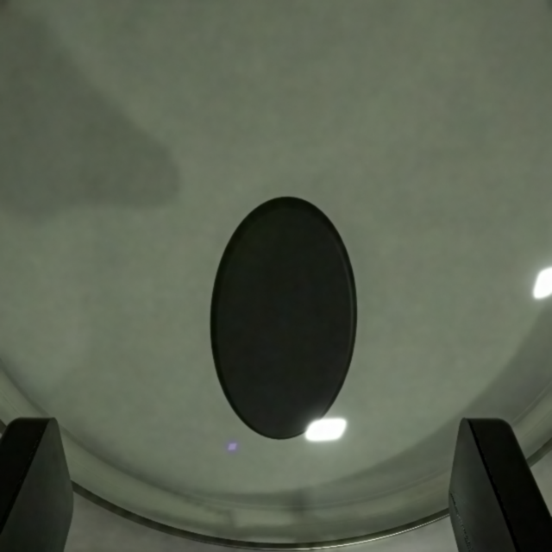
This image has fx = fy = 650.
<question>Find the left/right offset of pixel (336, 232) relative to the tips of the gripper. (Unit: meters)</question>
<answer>0.016 m right</answer>
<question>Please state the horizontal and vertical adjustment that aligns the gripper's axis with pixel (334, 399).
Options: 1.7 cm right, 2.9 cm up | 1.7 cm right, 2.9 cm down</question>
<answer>1.7 cm right, 2.9 cm down</answer>
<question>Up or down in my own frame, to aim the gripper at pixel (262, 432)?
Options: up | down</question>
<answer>down</answer>
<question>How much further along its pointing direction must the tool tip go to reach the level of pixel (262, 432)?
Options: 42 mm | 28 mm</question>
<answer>42 mm</answer>
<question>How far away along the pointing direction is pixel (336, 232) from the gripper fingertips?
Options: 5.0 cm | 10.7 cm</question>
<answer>5.0 cm</answer>
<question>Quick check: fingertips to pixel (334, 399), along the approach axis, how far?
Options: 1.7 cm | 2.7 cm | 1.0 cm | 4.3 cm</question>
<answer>4.3 cm</answer>
